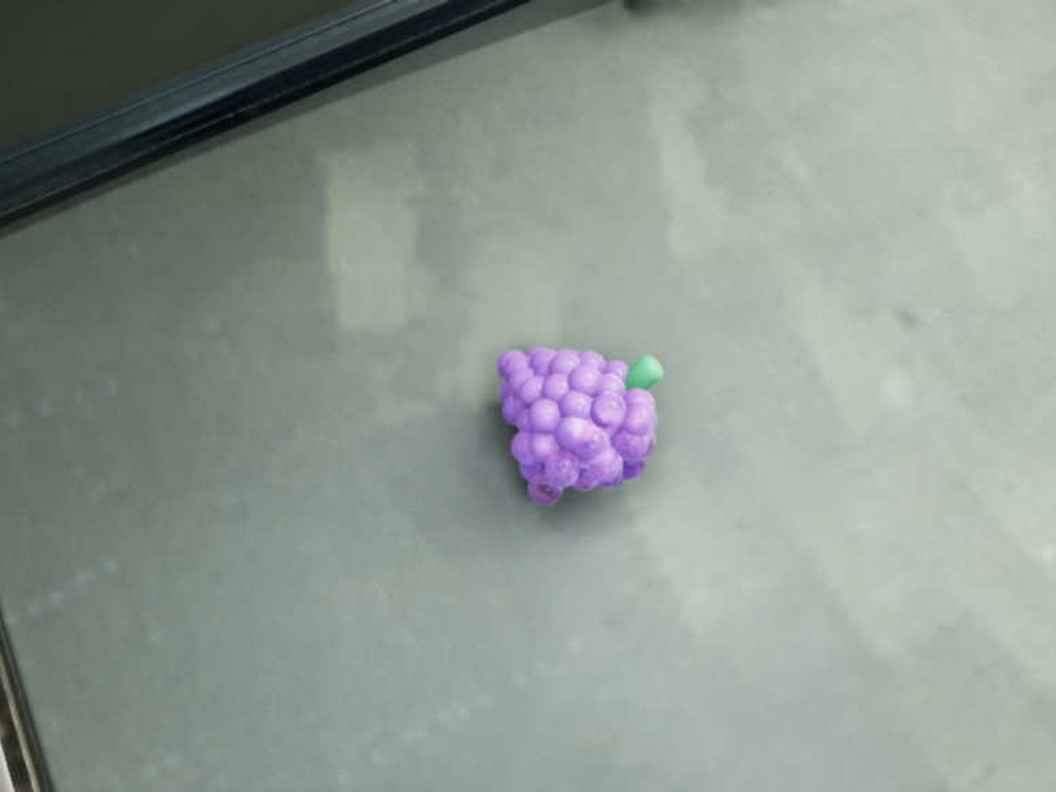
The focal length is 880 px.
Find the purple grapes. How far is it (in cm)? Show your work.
Position in the image: (552, 393)
Opposite edges: (517, 426), (655, 426)
Size in pixels = 655 - 517 = 138 px
Actual size ~ 4.7 cm
Distance = focal length * actual size / size in pixels = 880 * 4.7 / 138 = 30.0 cm
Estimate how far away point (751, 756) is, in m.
0.28
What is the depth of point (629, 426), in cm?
28.1
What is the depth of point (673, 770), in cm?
28.4
